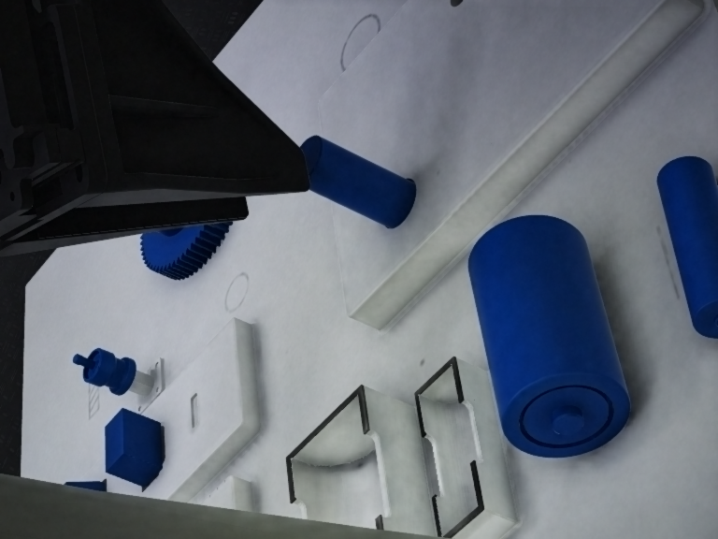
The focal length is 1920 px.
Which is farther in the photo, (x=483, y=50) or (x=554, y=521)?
(x=483, y=50)

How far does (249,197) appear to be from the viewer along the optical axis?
2.365ft

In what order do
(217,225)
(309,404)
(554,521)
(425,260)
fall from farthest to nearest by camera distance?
(217,225) > (309,404) > (425,260) > (554,521)

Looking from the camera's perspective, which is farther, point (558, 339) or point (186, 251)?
point (186, 251)

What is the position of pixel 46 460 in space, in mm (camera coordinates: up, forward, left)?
(-78, 785, 128)

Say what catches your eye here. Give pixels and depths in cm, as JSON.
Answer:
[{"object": "blue stepped cylinder", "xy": [107, 366], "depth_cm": 71.1}, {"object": "blue upright peg", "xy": [357, 191], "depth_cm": 58.4}, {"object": "large blue cylinder", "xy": [533, 318], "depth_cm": 48.7}]

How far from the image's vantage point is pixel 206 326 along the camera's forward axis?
710 millimetres

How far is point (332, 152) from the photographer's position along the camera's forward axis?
579 mm

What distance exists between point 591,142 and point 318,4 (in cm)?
21.2

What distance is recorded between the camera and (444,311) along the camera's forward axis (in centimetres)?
58.0

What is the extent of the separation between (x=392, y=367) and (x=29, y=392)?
0.28m

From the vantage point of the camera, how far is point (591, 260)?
516 mm

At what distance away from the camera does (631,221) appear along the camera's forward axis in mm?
520

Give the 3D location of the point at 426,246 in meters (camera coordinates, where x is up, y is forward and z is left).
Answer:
(0.007, 0.580, -0.021)

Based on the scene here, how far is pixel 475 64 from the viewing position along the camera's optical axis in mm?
593

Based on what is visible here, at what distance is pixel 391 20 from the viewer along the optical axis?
650mm

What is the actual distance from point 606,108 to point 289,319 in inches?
6.26

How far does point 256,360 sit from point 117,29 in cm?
17.5
